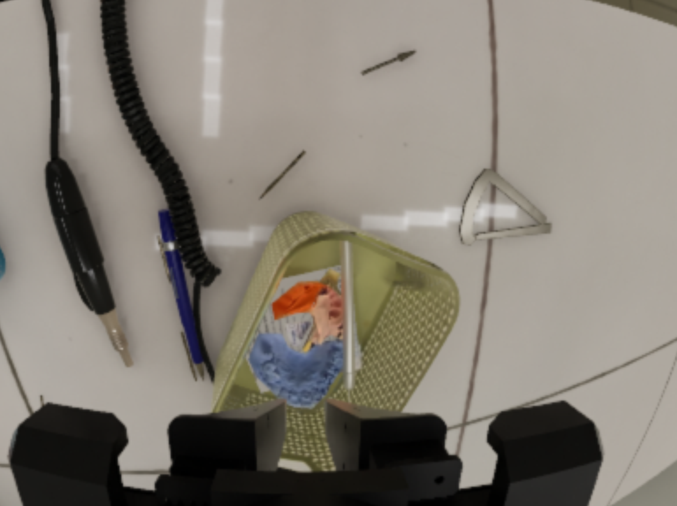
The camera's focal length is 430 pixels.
Check the distance from my fingertips to the blue dental model at <303, 375>. Answer in centimetres. Number only.

14.6

What's the distance to the black coiled cord at <162, 164> from the camera position, in centimetres? Number only.

28.5

What's the lateral misalignment of the blue pen at <169, 245> relative to the jaws, in centimetres? Number only. Positive means right.

-9.7

